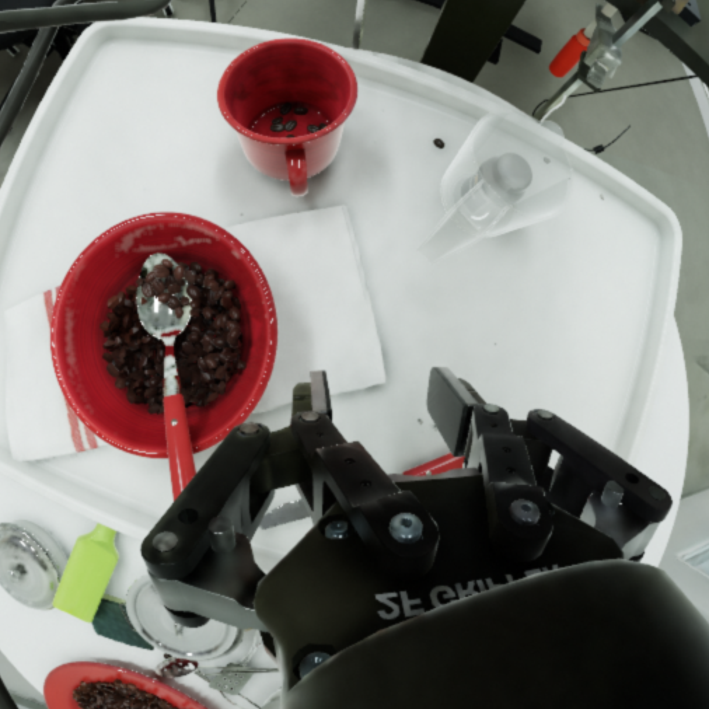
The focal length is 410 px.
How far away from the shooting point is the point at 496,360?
32.9 centimetres

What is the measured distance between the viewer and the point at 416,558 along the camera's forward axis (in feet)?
0.217

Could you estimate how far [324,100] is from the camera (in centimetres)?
28.6

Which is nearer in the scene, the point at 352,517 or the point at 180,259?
the point at 352,517

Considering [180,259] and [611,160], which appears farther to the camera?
[611,160]

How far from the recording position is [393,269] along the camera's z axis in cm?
31.7

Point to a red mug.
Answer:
(254, 100)

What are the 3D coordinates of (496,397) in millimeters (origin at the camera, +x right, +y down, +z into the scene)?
(120, 35, 330)

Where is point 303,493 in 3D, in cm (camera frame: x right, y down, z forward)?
(-1.5, 4.3, 12.0)

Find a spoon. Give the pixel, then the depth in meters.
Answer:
(152, 314), 0.274 meters

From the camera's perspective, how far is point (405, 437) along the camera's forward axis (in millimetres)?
322

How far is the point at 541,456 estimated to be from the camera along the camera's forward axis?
0.410 feet

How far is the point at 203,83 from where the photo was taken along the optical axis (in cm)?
29.3

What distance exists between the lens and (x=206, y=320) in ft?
0.955

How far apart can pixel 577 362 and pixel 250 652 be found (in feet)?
1.351

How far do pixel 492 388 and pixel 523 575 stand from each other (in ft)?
0.894

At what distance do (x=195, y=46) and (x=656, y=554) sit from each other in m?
0.752

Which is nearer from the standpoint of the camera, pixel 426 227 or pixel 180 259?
pixel 180 259

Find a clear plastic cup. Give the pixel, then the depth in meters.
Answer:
(540, 152), 0.263 meters

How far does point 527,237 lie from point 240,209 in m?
0.244
